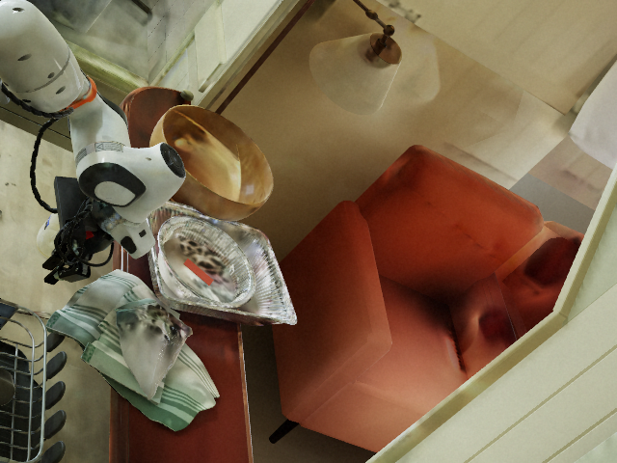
The distance from the camera to the round foil pan @ <215, 255> exceeds that to the grey plate rack @ <21, 412> by 0.37 meters.
Looking through the camera, the crumpled plastic packet @ <146, 339> is about 2.00 meters away.
As for the surface at <152, 112> and the surface at <300, 446>, the farther away is the surface at <300, 446>.
The depth of the surface at <93, 327> is 1.98 meters.
Seen from the camera, the surface at <226, 298> lies at a depth of 2.27 meters.
The range from the camera to the surface at <290, 305> is 2.30 meters.
